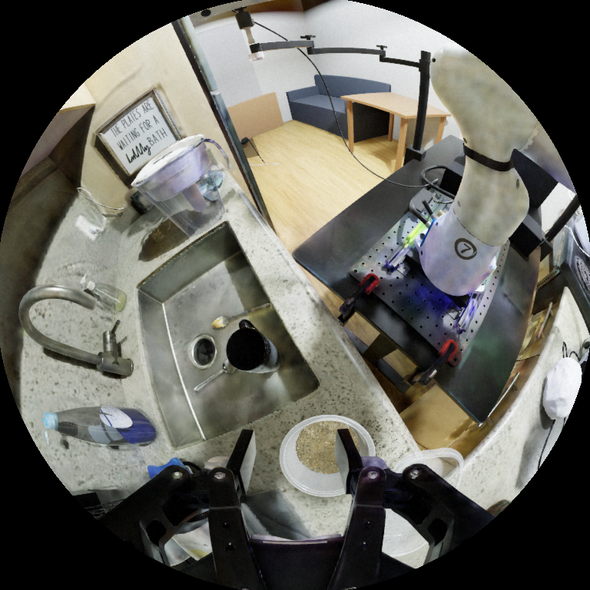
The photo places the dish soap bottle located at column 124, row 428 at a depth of 25.8 centimetres.
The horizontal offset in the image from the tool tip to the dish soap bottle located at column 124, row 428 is 35.5 centimetres to the left.
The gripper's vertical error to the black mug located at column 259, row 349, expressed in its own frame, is 4.7 centimetres down.
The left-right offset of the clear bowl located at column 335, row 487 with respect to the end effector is 6.1 centimetres to the right.
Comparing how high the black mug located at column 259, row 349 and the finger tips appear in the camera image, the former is higher.
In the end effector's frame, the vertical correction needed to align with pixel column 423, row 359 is 3.2 centimetres down.
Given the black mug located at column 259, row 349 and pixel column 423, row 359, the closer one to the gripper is pixel column 423, row 359.
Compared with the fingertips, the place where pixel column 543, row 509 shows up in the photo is lower.
